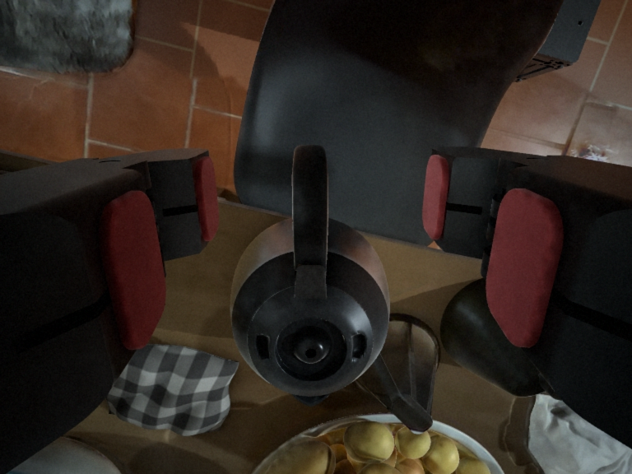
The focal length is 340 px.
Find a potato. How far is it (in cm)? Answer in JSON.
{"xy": [378, 443], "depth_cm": 33.7}
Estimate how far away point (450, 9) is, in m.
0.49
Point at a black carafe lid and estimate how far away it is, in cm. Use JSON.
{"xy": [295, 345], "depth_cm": 23.1}
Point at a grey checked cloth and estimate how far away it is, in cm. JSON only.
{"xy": [163, 377], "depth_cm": 35.7}
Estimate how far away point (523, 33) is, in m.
0.46
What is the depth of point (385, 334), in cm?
26.3
